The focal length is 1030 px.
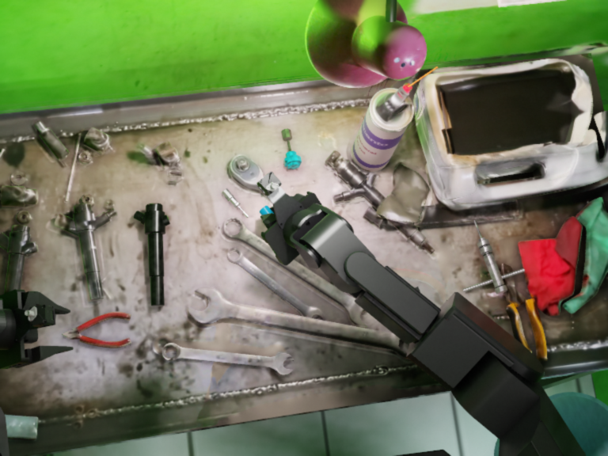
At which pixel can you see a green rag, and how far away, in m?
(596, 271), 1.668 m

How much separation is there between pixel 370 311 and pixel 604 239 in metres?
0.453

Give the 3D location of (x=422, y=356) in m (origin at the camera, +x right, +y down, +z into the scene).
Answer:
(0.165, 0.179, 1.441)

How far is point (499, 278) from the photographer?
1656 mm

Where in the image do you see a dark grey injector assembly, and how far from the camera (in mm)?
(345, 168), 1666 mm

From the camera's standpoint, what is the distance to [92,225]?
5.281 ft

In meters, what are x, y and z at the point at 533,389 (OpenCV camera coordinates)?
(0.316, 0.222, 1.424)

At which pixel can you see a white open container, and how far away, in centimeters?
(552,119), 168.2 centimeters

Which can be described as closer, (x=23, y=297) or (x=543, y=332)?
(x=23, y=297)

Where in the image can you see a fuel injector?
(86, 238)

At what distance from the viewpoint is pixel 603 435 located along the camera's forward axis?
216.8cm

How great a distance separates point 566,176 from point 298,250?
484 mm

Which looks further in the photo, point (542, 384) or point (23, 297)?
point (542, 384)

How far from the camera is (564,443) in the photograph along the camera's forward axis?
1320 mm

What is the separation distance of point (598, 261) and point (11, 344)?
36.23 inches

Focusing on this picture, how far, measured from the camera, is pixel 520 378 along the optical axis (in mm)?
1424

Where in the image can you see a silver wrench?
[294, 267]

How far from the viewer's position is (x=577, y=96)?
1.663 meters

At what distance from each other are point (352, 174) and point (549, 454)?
57.4cm

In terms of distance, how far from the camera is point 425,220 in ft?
5.506

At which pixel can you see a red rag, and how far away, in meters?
(557, 262), 1.675 meters

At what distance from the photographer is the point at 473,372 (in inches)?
57.09

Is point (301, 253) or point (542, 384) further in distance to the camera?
point (542, 384)
